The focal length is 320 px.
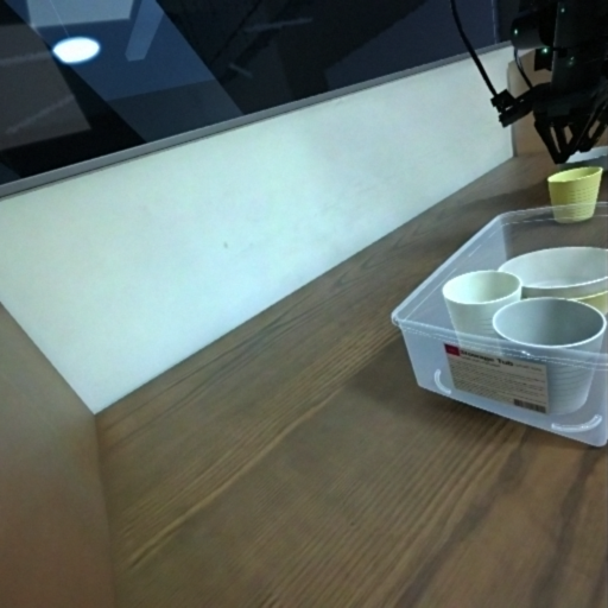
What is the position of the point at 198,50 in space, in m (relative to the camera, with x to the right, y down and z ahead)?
(-0.199, -0.480, 0.609)

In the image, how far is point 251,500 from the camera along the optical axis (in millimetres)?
316

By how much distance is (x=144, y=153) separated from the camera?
0.55 meters

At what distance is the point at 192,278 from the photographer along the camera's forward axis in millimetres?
633

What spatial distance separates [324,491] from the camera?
0.30m

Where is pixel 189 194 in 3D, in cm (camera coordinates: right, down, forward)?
(-21.6, -20.7, 60.6)

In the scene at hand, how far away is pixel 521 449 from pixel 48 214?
2.199 ft

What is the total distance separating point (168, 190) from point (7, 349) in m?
0.34

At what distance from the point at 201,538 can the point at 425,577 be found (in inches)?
7.78

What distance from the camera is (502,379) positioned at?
274mm

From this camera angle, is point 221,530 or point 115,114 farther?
point 115,114

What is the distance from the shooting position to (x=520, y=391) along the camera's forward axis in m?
0.27

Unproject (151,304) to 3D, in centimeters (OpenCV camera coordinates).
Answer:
(-28.3, 0.1, 59.7)

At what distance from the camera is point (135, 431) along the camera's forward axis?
483 mm

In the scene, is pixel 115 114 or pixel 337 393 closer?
pixel 337 393

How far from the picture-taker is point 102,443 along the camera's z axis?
48.4 centimetres

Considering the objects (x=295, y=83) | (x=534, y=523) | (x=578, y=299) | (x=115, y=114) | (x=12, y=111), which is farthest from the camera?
(x=295, y=83)

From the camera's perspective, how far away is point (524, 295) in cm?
37.2

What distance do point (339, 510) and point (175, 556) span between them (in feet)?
0.51

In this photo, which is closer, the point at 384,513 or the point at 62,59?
the point at 384,513

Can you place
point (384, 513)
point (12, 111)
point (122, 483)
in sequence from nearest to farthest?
1. point (384, 513)
2. point (122, 483)
3. point (12, 111)

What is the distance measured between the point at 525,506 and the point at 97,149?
2.375 ft

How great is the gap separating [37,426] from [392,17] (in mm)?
1168
